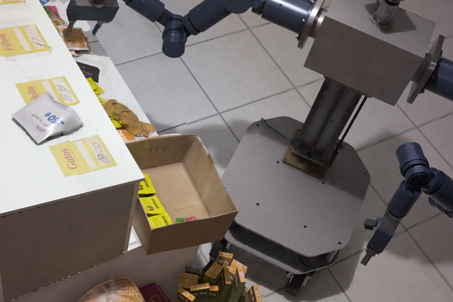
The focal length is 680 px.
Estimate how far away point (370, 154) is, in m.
3.345
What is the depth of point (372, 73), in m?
1.949
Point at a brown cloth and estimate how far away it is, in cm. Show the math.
Location: (142, 127)
Edge pixels: (104, 103), (150, 134)
Apparent size = sqrt((150 - 104)**2 + (134 - 103)**2) = 55 px
Real size ~ 18.7 cm
Depth = focal length * real size / apparent size = 680 * 18.7 / 55 = 231.2 cm
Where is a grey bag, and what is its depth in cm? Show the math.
Location: (51, 121)
Edge pixels: (28, 133), (67, 106)
Apparent size = sqrt((67 - 28)**2 + (133 - 106)**2) = 47 px
Real size ~ 12.3 cm
Depth = focal length * real size / apparent size = 680 * 12.3 / 47 = 178.0 cm
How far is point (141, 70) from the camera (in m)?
3.423
